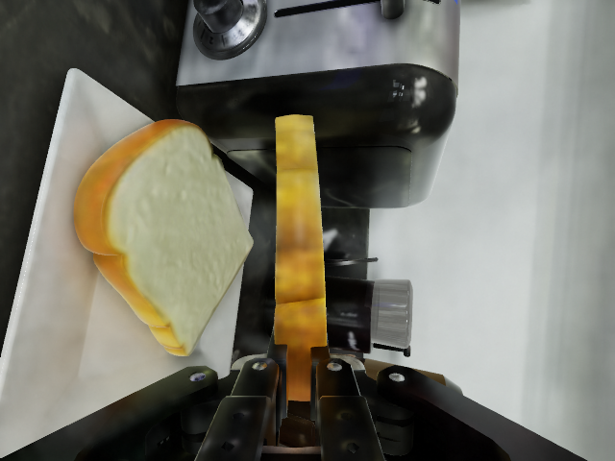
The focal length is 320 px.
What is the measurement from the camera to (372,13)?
18.1 cm

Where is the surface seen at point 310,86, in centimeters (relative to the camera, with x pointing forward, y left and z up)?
(18.8, -0.2, 8.3)

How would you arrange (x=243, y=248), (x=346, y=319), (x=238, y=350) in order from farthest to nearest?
(x=346, y=319) > (x=238, y=350) > (x=243, y=248)

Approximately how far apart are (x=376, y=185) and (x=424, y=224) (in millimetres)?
253

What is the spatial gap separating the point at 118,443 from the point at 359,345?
0.32 m

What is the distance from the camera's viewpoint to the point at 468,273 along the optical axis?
1.648 ft

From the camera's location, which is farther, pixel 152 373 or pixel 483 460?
pixel 152 373

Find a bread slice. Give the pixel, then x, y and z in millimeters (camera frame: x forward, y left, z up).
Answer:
(298, 199), at (148, 4, 14)

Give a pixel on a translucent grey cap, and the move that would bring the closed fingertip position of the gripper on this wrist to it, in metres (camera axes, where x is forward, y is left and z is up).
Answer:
(390, 300), offset (0.207, -0.094, -0.025)

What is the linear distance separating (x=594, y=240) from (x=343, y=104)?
47.5cm

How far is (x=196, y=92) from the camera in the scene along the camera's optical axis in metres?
0.21

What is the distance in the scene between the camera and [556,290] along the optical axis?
47.0 cm

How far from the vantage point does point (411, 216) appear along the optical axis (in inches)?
20.58

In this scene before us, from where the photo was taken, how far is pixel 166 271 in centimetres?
19.0

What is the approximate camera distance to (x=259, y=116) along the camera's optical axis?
201 mm

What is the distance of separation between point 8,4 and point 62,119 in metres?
0.05

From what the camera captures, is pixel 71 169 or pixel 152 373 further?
pixel 152 373

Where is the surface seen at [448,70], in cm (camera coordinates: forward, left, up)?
(18.0, -7.8, 8.9)

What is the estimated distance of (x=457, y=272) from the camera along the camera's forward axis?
507 mm
